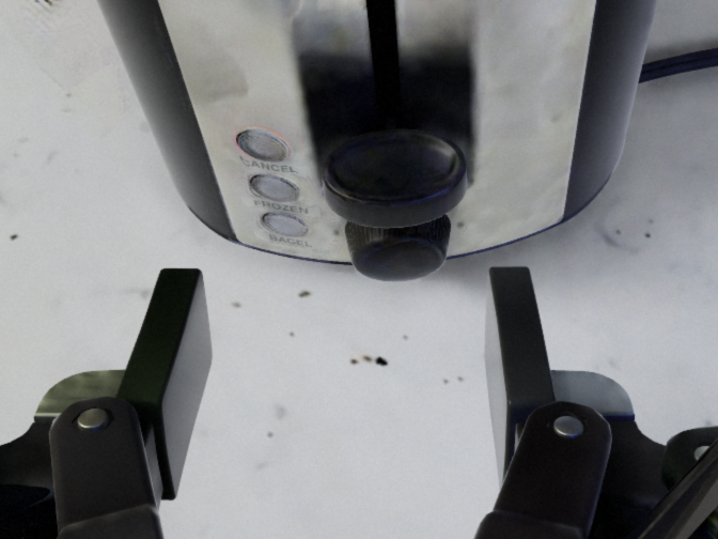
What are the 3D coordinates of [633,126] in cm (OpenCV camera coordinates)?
(9.5, -4.9, 33.3)

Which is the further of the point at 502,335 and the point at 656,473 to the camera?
the point at 502,335

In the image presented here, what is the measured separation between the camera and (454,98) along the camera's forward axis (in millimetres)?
232

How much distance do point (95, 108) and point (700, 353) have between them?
22.4 centimetres

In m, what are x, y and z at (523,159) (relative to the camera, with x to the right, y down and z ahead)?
(0.043, -0.029, 0.255)

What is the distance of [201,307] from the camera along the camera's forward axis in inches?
6.87

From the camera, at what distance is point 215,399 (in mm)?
303

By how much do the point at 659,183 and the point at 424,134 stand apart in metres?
0.12

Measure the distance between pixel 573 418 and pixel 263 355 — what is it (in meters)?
0.18

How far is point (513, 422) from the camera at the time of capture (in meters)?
0.14

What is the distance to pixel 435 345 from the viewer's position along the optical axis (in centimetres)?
30.5

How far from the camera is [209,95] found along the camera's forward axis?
0.23m

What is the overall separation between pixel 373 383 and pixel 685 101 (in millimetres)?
149

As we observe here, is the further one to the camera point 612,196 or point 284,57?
point 612,196

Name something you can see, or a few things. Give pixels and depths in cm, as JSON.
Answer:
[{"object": "power cord", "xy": [684, 60], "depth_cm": 33.1}]

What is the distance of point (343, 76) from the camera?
0.23m

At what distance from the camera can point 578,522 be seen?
12.0 cm

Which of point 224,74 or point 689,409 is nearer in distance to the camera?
point 224,74
